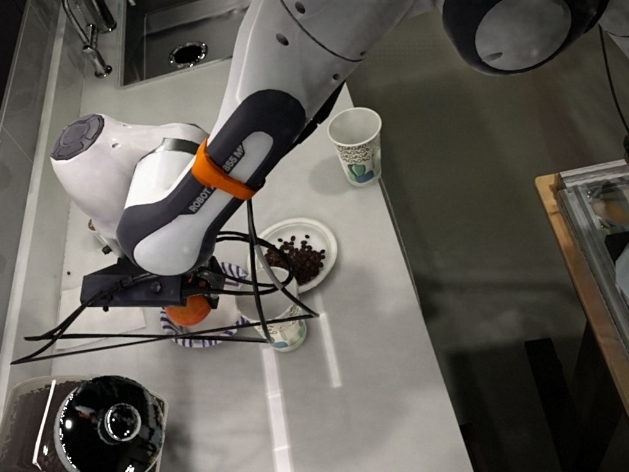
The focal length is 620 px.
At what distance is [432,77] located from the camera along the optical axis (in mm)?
2517

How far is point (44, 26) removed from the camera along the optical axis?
53.68 inches

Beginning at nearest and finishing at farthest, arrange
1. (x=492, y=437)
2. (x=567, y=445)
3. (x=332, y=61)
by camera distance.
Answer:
(x=332, y=61) < (x=567, y=445) < (x=492, y=437)

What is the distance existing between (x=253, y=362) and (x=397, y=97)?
70.42 inches

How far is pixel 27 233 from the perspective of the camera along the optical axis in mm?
1036

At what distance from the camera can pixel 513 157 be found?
7.136 ft

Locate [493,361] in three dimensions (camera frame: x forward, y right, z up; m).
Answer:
(1.745, 0.504, -0.354)

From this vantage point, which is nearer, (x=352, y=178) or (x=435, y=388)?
(x=435, y=388)

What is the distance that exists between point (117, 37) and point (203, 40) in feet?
0.792

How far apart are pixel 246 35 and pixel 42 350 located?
0.484 meters

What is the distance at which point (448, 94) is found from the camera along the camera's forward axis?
243.4 centimetres

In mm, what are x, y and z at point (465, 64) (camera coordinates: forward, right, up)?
(2519, 615, 695)

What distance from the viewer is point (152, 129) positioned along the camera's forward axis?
67.7cm

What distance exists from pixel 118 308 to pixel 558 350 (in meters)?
1.239

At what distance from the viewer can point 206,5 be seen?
70.58 inches

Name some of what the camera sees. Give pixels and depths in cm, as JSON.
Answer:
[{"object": "paper cup", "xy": [350, 131], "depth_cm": 106.3}, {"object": "white plate", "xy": [328, 239], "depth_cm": 100.8}]

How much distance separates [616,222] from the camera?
3.369 feet

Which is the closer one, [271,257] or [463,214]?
[271,257]
